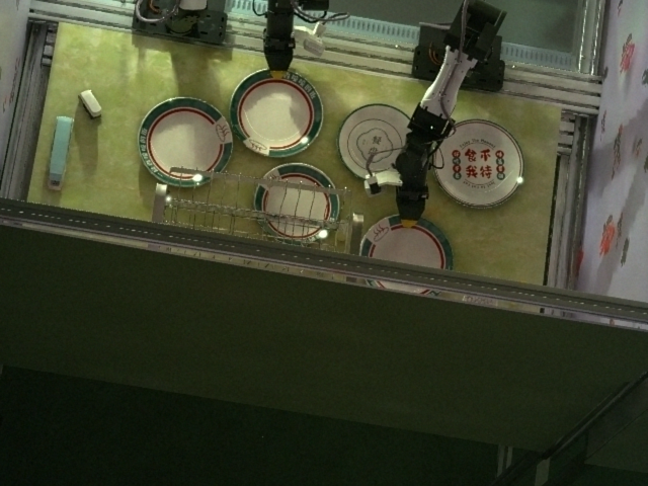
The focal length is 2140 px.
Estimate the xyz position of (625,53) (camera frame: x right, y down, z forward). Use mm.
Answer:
(631, -398, 4474)

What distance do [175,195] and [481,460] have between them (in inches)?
46.25

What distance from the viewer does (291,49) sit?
14.800ft

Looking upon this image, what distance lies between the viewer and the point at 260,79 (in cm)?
456.0

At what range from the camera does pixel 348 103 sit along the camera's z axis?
4.582m

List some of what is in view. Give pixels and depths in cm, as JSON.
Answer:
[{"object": "white plate", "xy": [280, 106], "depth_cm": 455.7}, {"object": "small white block", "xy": [84, 97], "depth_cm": 448.9}, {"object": "blue green block", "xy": [55, 169], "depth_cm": 440.1}, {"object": "silver dish rack", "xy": [353, 227], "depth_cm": 407.5}]

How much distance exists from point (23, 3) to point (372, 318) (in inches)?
50.06

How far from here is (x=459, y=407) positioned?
4.167 metres

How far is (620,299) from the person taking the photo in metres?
3.467

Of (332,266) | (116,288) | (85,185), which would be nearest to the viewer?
(332,266)

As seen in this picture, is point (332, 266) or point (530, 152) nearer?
point (332, 266)

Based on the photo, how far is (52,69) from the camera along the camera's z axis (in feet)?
14.872

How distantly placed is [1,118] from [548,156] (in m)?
1.166

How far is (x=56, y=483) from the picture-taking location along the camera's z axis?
5.068 metres

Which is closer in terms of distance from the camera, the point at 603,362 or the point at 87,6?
the point at 603,362

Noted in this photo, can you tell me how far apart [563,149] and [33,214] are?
62.09 inches

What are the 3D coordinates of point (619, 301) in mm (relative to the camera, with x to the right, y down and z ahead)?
(479, 95, 3466)

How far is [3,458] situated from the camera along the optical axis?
507.2cm
